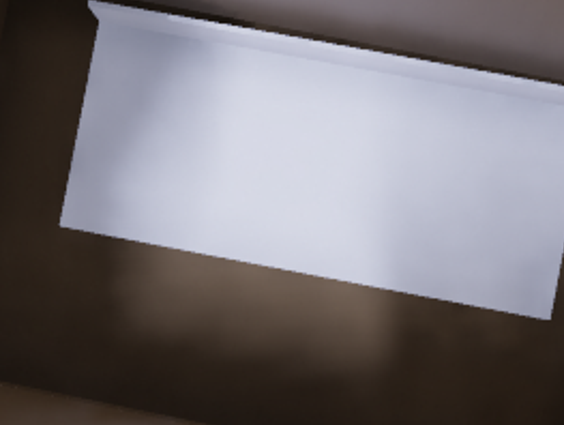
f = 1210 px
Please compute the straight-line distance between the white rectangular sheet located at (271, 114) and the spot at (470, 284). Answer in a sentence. The distance of the white rectangular sheet located at (271, 114) from the spot at (470, 284) is about 4.7 cm.
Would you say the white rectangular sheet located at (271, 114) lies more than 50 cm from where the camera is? nope
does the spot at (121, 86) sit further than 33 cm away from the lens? nope
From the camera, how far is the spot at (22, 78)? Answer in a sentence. The distance between the lens and the spot at (22, 78) is 22.6 cm.
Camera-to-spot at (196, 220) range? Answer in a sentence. In this image, the depth of the spot at (196, 220) is roughly 22.0 cm.
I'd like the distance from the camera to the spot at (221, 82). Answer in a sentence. By my estimate, the spot at (221, 82) is 22.2 cm from the camera.
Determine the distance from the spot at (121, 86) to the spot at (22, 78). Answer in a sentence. The distance separating the spot at (121, 86) and the spot at (22, 78) is roughly 1.9 cm.
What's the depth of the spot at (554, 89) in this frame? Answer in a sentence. By my estimate, the spot at (554, 89) is 20.9 cm from the camera.
